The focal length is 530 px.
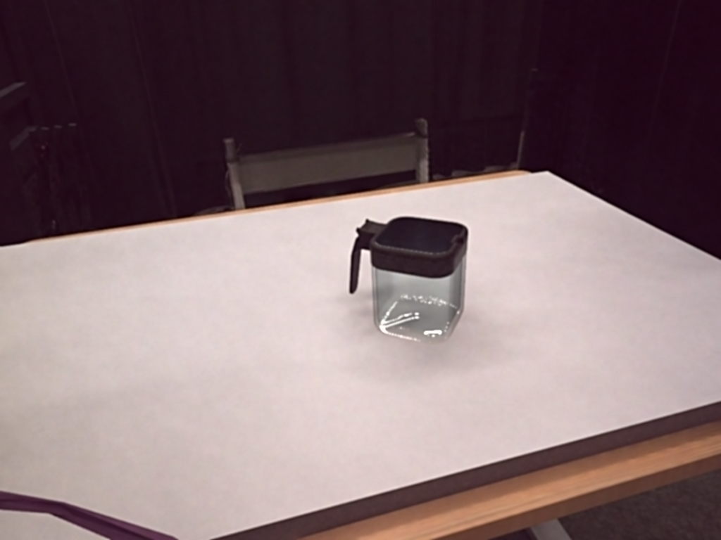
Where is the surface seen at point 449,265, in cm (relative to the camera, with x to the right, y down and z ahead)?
(7.2, -0.4, 43.4)

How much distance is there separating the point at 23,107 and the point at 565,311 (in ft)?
6.88

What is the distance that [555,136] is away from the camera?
168.2 centimetres

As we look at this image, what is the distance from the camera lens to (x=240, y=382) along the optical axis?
17.27 inches

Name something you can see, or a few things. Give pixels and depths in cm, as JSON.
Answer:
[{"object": "clear glass jar", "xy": [430, 305], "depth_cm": 45.0}]

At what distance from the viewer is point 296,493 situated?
13.35 inches

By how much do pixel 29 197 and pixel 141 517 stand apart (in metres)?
1.72

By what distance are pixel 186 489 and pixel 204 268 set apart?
316 mm

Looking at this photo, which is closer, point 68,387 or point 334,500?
point 334,500

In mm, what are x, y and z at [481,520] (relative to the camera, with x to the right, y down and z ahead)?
(77, 159, 339)

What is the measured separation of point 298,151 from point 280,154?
2.93 inches

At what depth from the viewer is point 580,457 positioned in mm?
377

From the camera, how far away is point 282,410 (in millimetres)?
407

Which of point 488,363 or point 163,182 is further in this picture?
point 163,182

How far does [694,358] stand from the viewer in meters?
0.44

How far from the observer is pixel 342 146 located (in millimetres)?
2189

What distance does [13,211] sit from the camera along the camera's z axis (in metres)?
1.65

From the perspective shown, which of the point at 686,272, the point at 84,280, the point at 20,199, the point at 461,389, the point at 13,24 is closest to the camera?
the point at 461,389
